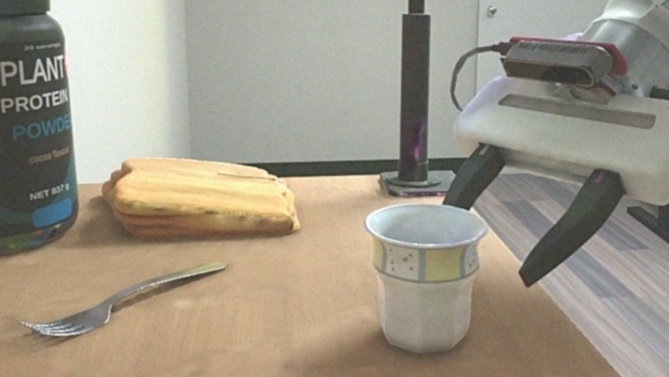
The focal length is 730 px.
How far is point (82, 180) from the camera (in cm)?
177.3
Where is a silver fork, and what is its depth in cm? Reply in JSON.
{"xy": [93, 321], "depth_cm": 52.2}
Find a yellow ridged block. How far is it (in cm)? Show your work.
Position in the image: (194, 211)
Edge pixels: (103, 198), (293, 198)
Span in pixels = 293 - 103 = 190 px
Physical span ~ 19.1 cm
Depth = focal length * physical span / span in pixels = 730 * 19.1 / 190 = 73.4 cm
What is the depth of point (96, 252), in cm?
65.7
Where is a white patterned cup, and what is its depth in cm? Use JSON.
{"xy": [418, 264], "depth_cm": 46.7}
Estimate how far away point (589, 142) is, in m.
0.55
